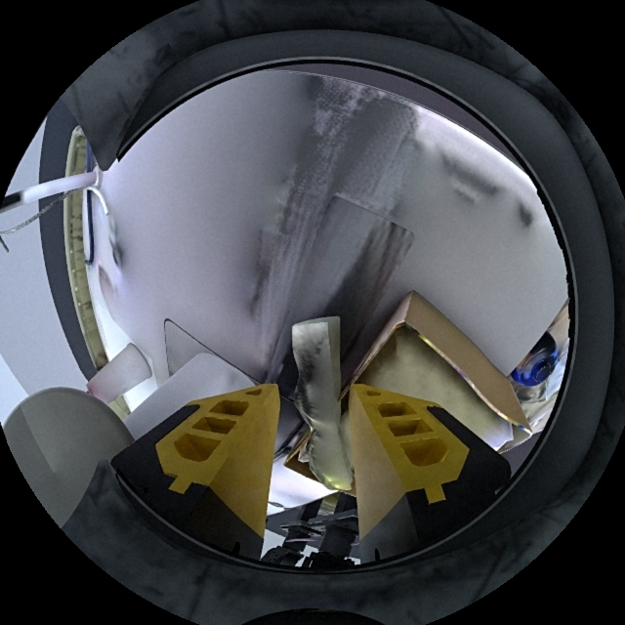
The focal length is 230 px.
Q: Of the spot at (270,275) and the cardboard box @ (414,318), which is a longer way from the camera?
[A] the cardboard box @ (414,318) [B] the spot at (270,275)
A: [B] the spot at (270,275)
Q: Of the spot at (355,97) and the spot at (212,343), which is a longer way from the camera?
[A] the spot at (212,343) [B] the spot at (355,97)
A: [A] the spot at (212,343)
Q: Of the spot at (320,238) and the spot at (459,223), which is a longer way from the camera?
[A] the spot at (320,238) [B] the spot at (459,223)
A: [A] the spot at (320,238)
